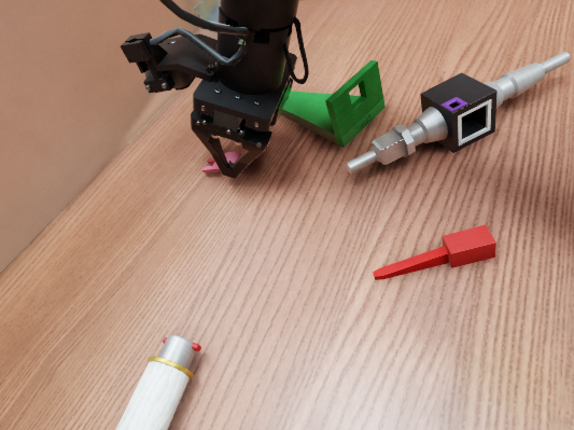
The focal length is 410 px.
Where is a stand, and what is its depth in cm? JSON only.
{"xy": [325, 112], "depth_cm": 42.3}
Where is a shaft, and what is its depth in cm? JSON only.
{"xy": [474, 115], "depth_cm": 34.2}
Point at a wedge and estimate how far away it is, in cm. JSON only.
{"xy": [471, 247], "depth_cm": 25.7}
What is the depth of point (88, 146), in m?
0.509
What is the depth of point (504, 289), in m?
0.249
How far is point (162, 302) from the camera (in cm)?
33.6
